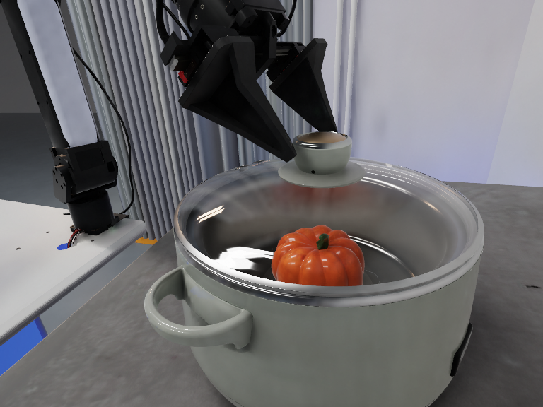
> farther from camera: the clear glass lid located at (384, 227) than the point at (29, 285)?
nope
> farther from camera: the point at (327, 83) than the point at (456, 279)?
yep
> farther from camera: the point at (37, 99) than the steamer located at (362, 367)?
yep
> farther from camera: the point at (66, 167) than the point at (438, 351)?
yep
